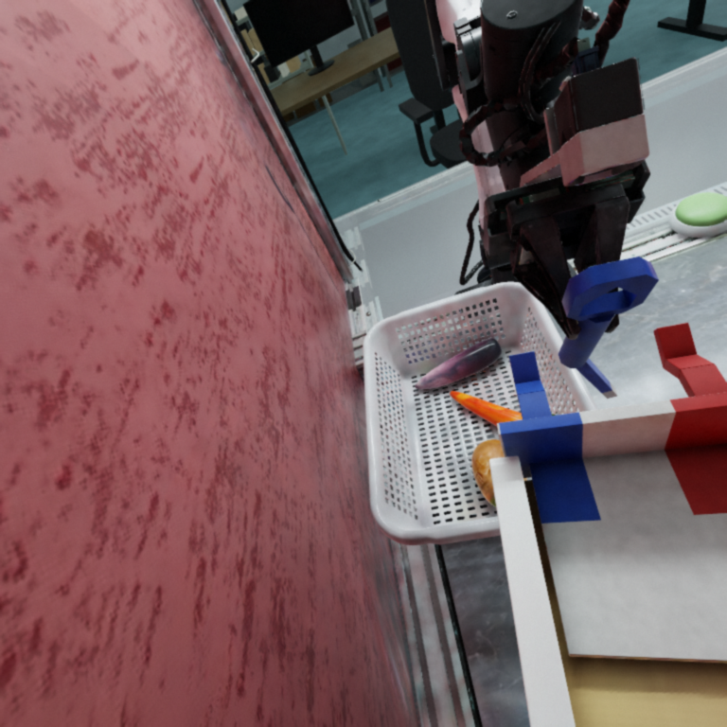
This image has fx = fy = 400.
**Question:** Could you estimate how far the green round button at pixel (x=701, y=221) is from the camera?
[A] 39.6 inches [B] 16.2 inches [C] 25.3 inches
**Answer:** C

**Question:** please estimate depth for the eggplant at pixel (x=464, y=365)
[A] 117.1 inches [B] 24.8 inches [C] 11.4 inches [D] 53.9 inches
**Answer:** B

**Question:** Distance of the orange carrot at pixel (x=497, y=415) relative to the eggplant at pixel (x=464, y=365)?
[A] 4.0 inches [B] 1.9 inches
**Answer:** A

